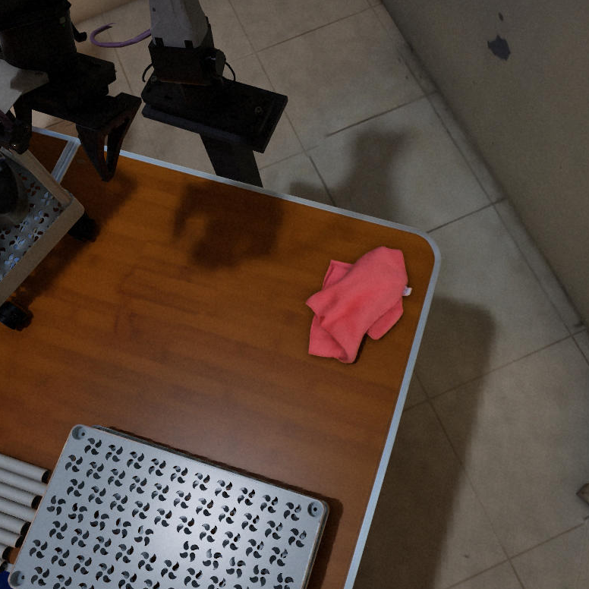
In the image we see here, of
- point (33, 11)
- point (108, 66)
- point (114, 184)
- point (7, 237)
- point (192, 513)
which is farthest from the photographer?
point (114, 184)

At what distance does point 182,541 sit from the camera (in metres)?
0.670

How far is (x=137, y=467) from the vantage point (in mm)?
739

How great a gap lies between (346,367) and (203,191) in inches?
13.68

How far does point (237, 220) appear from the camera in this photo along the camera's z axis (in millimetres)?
883

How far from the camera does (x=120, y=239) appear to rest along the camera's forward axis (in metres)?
0.890

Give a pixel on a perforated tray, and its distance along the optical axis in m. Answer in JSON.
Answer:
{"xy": [82, 434], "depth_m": 0.752}

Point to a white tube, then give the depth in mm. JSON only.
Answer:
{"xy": [6, 537], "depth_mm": 743}

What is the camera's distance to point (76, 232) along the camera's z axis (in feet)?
2.845

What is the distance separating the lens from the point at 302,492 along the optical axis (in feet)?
2.433

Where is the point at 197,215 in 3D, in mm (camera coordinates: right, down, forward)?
(-144, -118, 892)

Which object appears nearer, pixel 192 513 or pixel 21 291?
pixel 192 513

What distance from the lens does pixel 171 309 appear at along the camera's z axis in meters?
0.844

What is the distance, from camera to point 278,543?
2.163 feet

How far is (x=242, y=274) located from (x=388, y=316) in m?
0.218

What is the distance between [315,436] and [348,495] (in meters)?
0.084

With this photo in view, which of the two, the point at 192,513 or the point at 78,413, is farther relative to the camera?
the point at 78,413

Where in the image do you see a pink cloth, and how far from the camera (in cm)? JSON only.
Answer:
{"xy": [367, 284], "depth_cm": 80.5}

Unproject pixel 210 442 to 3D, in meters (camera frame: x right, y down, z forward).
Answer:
(-0.109, 0.193, 0.775)

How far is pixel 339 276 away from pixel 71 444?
1.333ft
